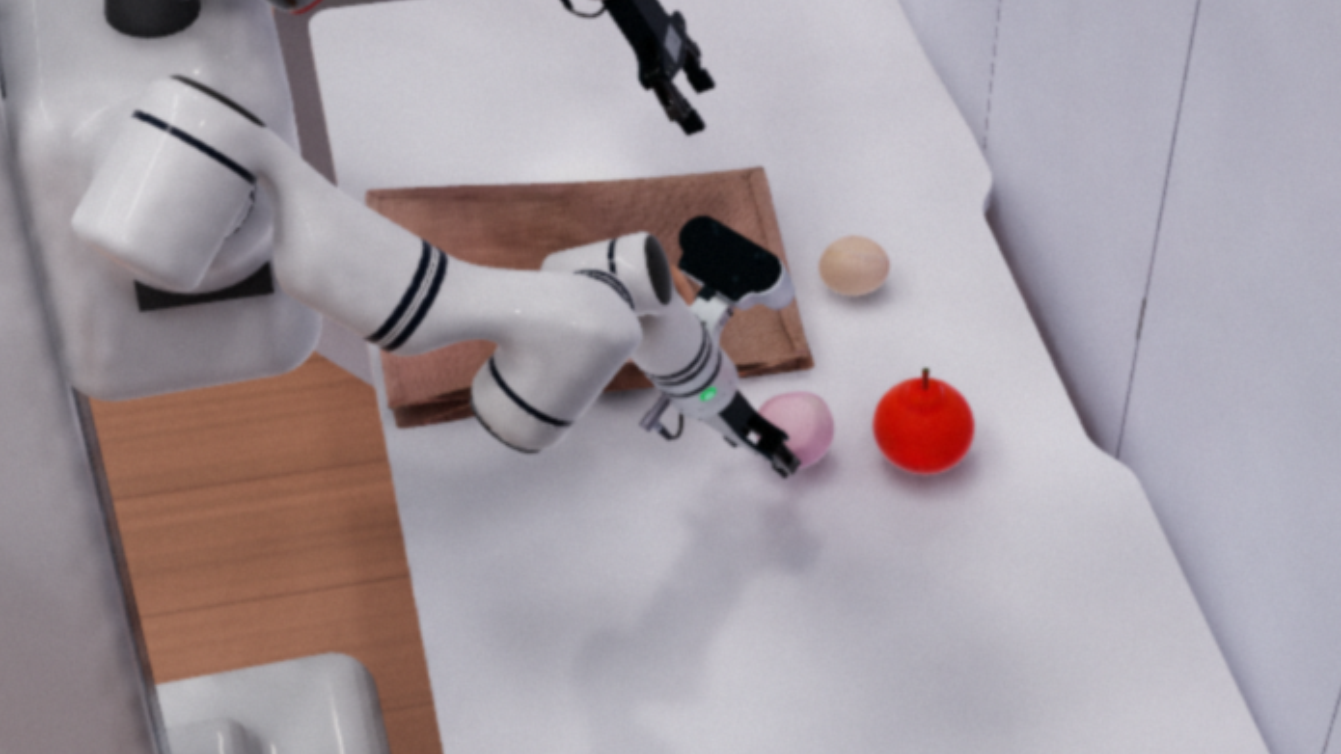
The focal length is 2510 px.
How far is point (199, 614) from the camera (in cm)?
293.9
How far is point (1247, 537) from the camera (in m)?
1.87
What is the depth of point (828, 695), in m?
1.92
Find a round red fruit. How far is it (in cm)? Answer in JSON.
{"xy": [930, 409], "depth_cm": 203.9}
